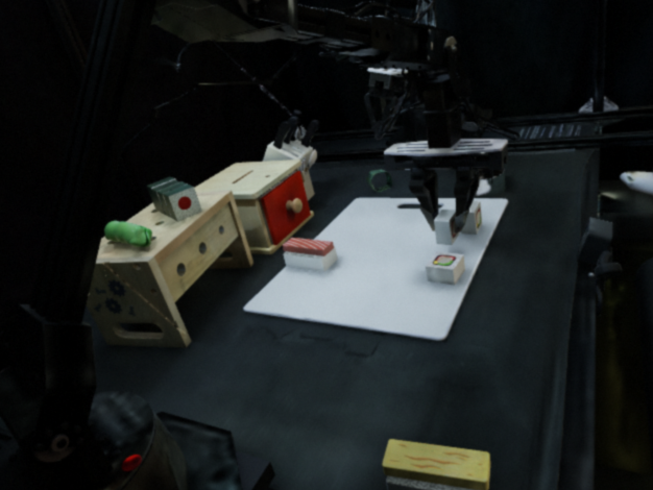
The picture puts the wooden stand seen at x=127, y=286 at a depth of 0.58 m.
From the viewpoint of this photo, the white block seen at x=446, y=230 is 0.64 m away.
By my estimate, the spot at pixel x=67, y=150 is 0.32 m from the camera.
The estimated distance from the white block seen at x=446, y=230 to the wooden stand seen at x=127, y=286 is 0.40 m.
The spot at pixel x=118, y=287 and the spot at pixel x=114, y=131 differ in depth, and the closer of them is the spot at pixel x=114, y=131.
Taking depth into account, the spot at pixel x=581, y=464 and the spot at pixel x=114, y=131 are 0.41 m apart.
